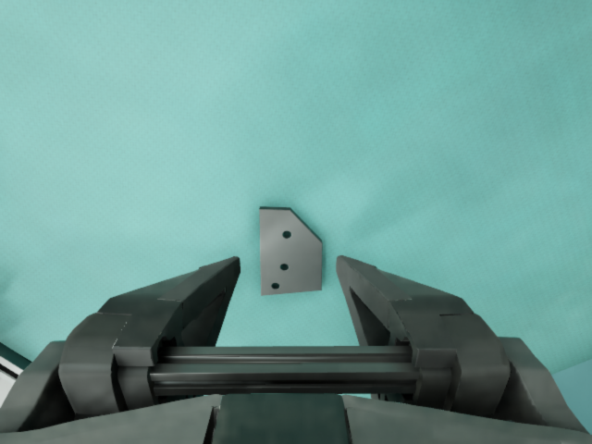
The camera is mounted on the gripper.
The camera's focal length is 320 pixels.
Q: What's the distance from my viewpoint to pixel [306, 272]? Give it in cm. Just the number.
A: 19.9
Q: Which sits closer to the camera, the plate @ [303, 243] or pixel [171, 291], in this frame?
A: pixel [171, 291]
Q: Estimate the camera's range to pixel [16, 324]. Give it in cm. Just the number.
A: 21.4
Q: I'd like to know which is nearer the camera: pixel [43, 205] or pixel [173, 348].
A: pixel [173, 348]
Q: What's the distance from my viewpoint to pixel [443, 190]? Give it in cm. Just the number.
A: 17.9
